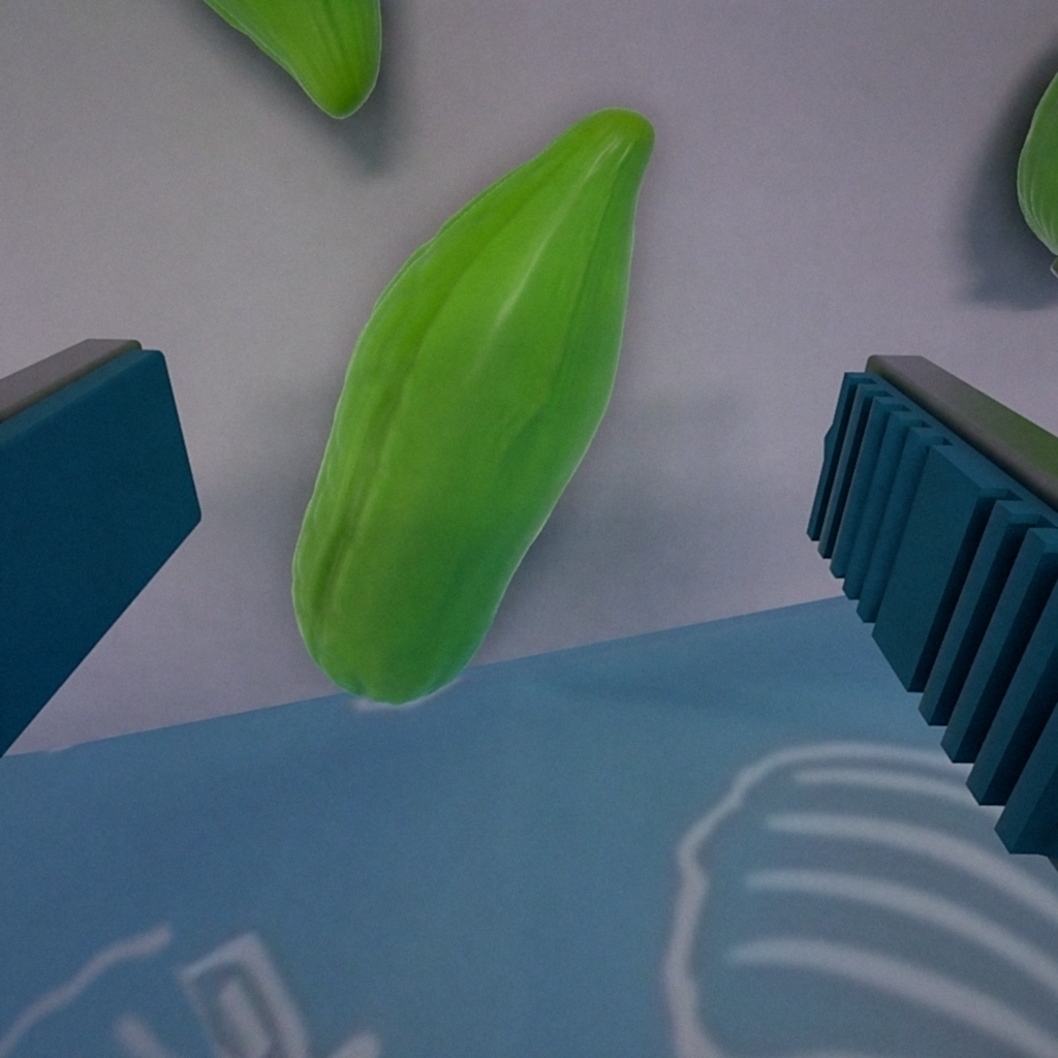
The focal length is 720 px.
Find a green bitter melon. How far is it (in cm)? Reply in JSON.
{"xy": [427, 461], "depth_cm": 12.6}
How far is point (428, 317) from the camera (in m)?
0.121
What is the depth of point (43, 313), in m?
0.164
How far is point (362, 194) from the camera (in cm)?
15.1
